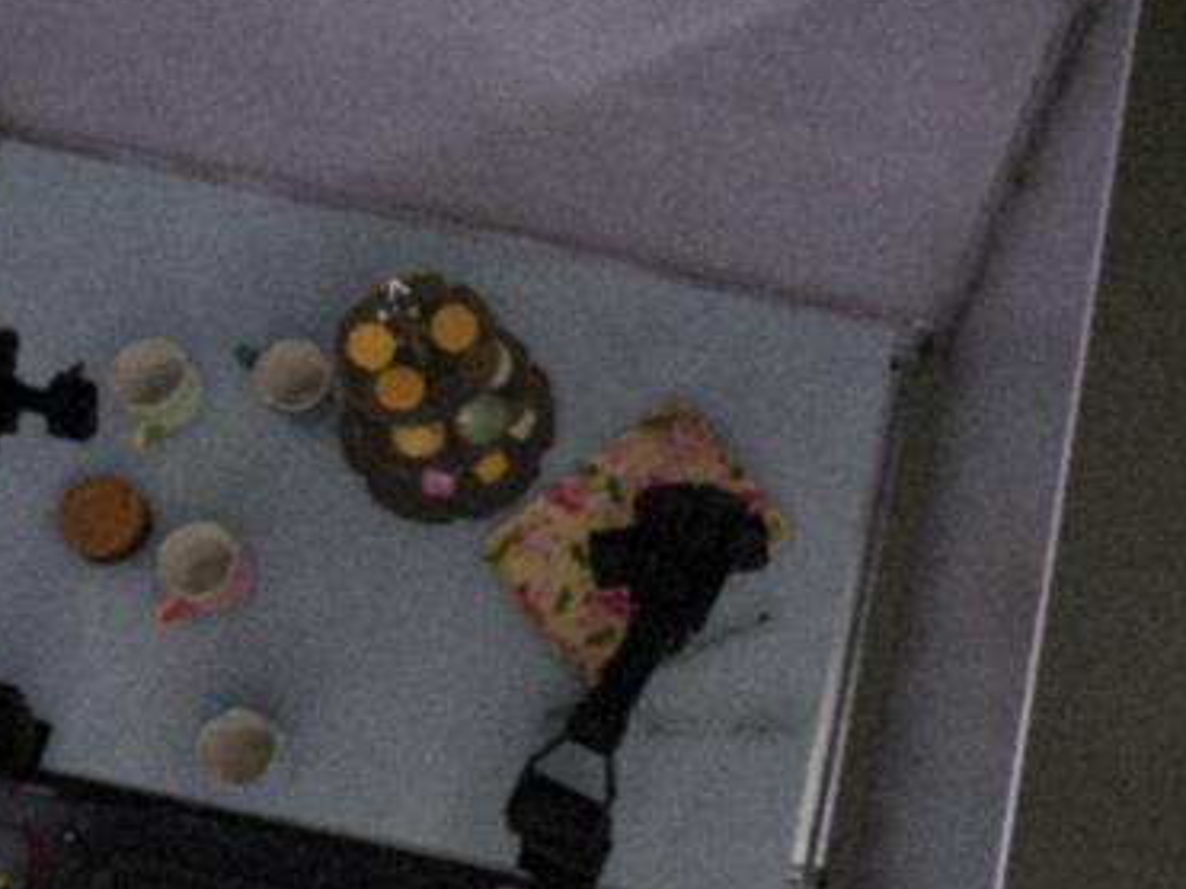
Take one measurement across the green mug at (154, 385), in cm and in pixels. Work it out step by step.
Real size ≈ 10.5 cm
Opposite edges: (138, 339), (169, 428)
Size in the image = √((169 − 138)² + (428 − 339)²) = 94 px
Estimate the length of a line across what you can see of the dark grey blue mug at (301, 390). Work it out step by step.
Real size ≈ 10.6 cm
Opposite edges: (273, 345), (323, 425)
Size in the image = √((323 − 273)² + (425 − 345)²) = 94 px
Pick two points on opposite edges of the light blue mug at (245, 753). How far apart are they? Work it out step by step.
Real size ≈ 9.8 cm
Opposite edges: (201, 731), (285, 773)
Size in the image = √((285 − 201)² + (773 − 731)²) = 94 px
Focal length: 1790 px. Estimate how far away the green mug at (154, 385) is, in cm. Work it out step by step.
Depth = focal length × real size ÷ size in the image = 1790 × 10.5 ÷ 94 = 199.9 cm
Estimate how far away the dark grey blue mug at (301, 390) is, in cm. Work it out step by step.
Depth = focal length × real size ÷ size in the image = 1790 × 10.6 ÷ 94 = 201.9 cm
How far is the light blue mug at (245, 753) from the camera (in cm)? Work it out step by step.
Depth = focal length × real size ÷ size in the image = 1790 × 9.8 ÷ 94 = 186.6 cm
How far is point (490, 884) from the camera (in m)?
1.956
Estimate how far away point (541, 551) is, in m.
2.046
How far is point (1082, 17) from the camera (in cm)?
143.4
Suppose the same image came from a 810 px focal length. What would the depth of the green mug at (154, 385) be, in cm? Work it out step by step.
Depth = focal length × real size ÷ size in the image = 810 × 10.5 ÷ 94 = 90.5 cm
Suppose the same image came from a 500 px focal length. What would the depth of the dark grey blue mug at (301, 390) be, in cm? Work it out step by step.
Depth = focal length × real size ÷ size in the image = 500 × 10.6 ÷ 94 = 56.4 cm
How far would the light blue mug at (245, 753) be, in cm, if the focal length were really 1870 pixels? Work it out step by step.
Depth = focal length × real size ÷ size in the image = 1870 × 9.8 ÷ 94 = 195.0 cm
